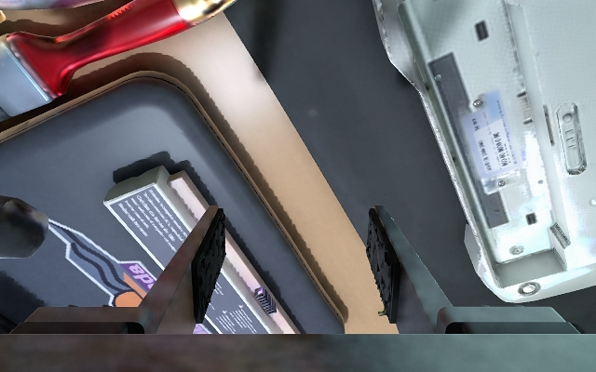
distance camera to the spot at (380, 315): 36.4 cm
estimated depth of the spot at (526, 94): 23.3 cm
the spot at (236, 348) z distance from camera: 8.4 cm
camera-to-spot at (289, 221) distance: 30.6 cm
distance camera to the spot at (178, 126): 23.5 cm
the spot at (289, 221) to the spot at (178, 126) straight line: 10.7 cm
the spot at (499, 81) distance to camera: 22.9 cm
